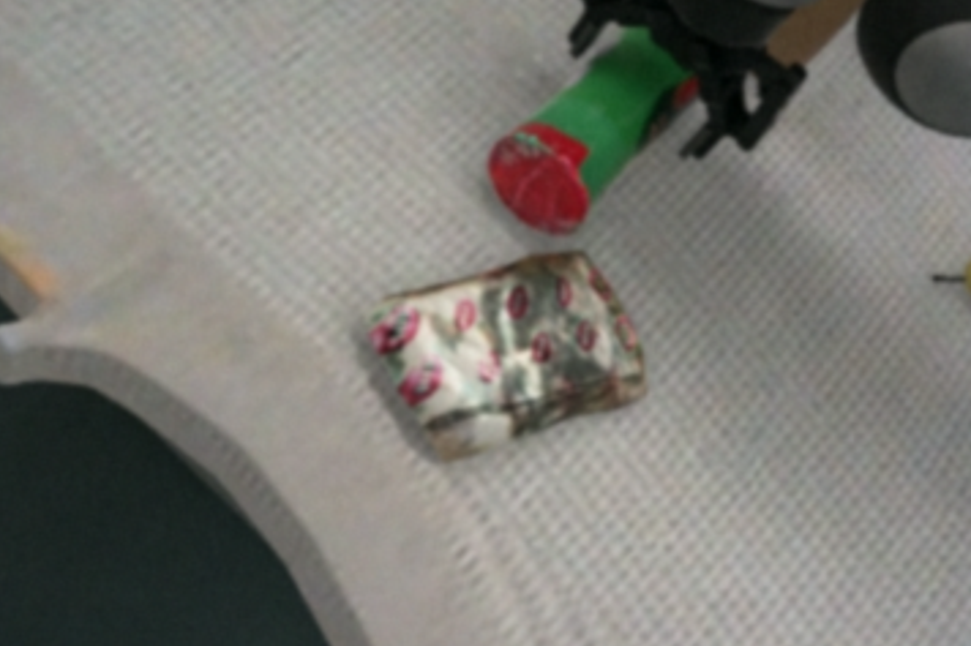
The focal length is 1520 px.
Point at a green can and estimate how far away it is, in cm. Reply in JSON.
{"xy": [563, 140], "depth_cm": 87.0}
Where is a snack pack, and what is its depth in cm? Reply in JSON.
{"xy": [481, 377], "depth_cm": 82.3}
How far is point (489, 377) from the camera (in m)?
0.826
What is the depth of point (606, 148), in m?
0.886
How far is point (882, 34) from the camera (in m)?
0.678
